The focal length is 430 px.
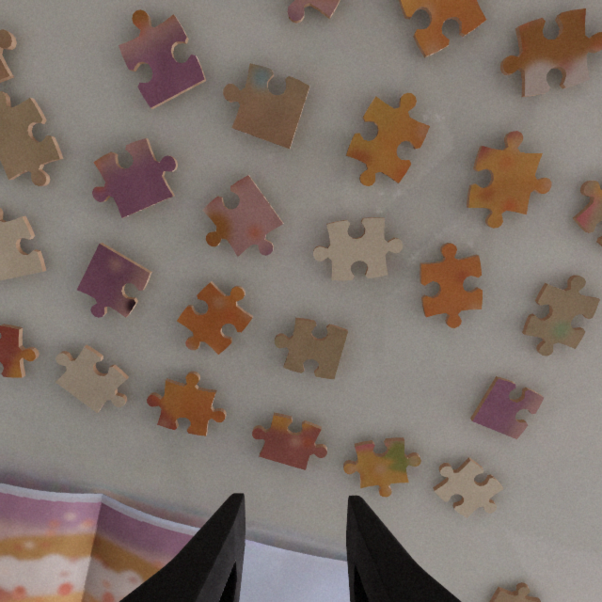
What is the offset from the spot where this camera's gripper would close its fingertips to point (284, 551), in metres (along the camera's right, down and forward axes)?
(-0.005, 0.040, 0.053)

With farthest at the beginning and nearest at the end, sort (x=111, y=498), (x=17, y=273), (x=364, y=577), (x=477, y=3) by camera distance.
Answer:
(x=111, y=498), (x=17, y=273), (x=477, y=3), (x=364, y=577)

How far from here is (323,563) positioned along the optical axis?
164mm

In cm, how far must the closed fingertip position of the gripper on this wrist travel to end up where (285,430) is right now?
4.3

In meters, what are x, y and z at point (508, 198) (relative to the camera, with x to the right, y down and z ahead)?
(0.061, -0.030, 0.127)

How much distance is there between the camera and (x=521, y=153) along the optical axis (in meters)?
0.123

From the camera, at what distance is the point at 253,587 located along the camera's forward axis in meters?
0.166

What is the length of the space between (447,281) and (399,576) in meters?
0.087

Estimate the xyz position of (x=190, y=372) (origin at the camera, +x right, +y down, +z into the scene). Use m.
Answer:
(-0.037, 0.024, 0.146)

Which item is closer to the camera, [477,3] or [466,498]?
[477,3]

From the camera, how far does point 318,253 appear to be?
13.2 cm

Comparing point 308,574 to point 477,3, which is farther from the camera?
point 308,574

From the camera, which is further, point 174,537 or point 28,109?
point 174,537

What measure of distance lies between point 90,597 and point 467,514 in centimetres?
15.0

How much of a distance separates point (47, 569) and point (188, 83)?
0.593 feet

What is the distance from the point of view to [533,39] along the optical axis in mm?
115

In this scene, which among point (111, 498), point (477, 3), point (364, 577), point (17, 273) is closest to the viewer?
point (364, 577)

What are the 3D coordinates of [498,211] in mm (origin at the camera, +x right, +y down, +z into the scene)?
(58, -26, 128)

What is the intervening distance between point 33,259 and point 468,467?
160mm

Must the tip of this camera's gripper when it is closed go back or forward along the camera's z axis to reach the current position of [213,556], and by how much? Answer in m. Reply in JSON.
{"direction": "back", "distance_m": 0.034}

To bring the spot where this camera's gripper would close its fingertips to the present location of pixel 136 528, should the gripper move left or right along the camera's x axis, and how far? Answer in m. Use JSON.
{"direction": "left", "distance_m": 0.059}

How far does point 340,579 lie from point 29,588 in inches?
4.69

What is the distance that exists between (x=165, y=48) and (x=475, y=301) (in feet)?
0.379

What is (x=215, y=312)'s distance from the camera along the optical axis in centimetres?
13.8

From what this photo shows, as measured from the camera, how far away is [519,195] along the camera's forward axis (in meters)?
0.126

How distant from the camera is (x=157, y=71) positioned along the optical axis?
0.119 meters

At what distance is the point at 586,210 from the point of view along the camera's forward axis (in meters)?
0.127
